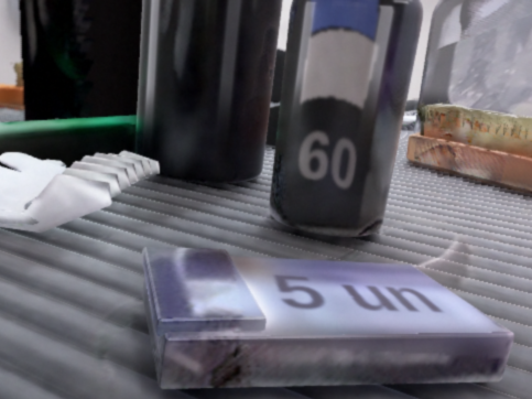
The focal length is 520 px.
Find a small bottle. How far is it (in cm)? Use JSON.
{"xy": [354, 75], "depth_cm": 13.5}
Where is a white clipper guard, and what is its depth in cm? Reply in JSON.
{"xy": [34, 203], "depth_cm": 12.9}
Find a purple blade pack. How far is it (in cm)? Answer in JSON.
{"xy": [279, 332], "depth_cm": 7.7}
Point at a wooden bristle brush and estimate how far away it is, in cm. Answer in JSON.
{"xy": [501, 148], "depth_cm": 25.6}
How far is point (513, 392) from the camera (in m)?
0.086
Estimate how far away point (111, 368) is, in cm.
8.1
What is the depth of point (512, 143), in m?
0.251
